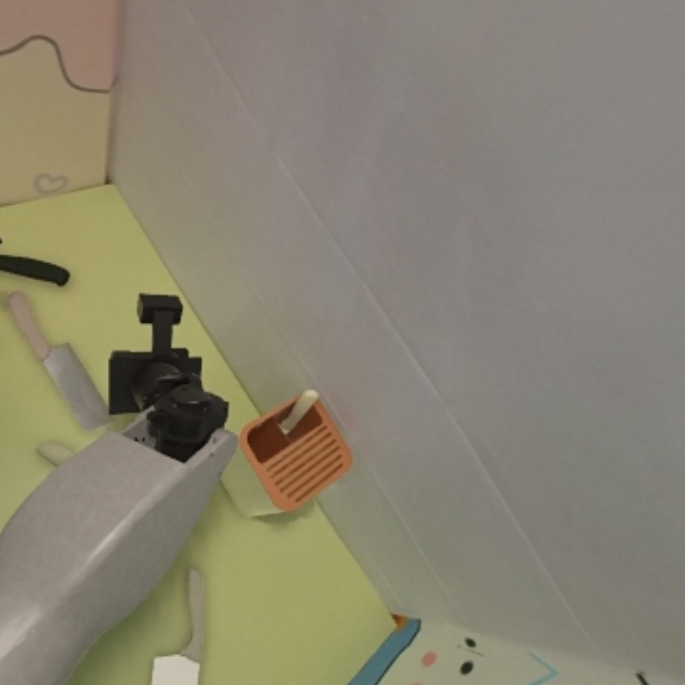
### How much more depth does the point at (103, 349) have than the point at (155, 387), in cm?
29.4 cm.

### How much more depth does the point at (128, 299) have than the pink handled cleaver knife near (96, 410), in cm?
10.6 cm.

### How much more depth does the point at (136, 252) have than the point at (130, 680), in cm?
27.0 cm.

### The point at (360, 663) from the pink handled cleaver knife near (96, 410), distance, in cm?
63.1 cm.

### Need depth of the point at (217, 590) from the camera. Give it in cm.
62.2 cm.

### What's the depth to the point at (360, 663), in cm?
68.2 cm.

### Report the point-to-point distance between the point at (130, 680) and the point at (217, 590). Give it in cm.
16.0 cm.

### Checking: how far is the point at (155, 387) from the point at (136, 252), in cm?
50.3 cm.

